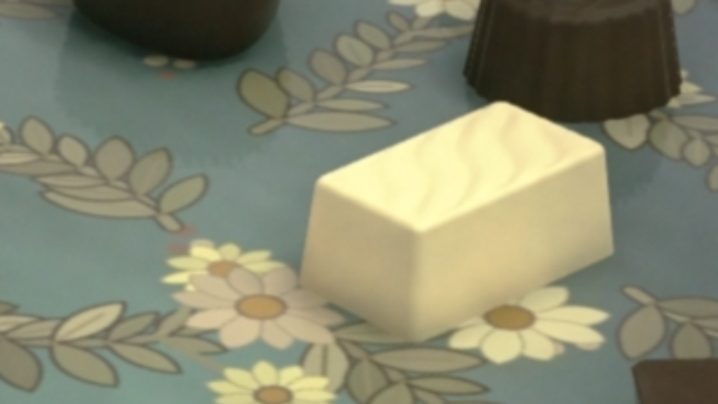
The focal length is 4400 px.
(1) What depth does the camera see the white rectangular chocolate seen at (x=422, y=215) at (centimetres)?
Solution: 51.9
(2) Estimate depth: the surface at (x=511, y=304). Measure in centimetres.
Solution: 53.0
(3) Checking: how far is the surface at (x=297, y=16) from my camera right now (centimetres)?
Solution: 60.3
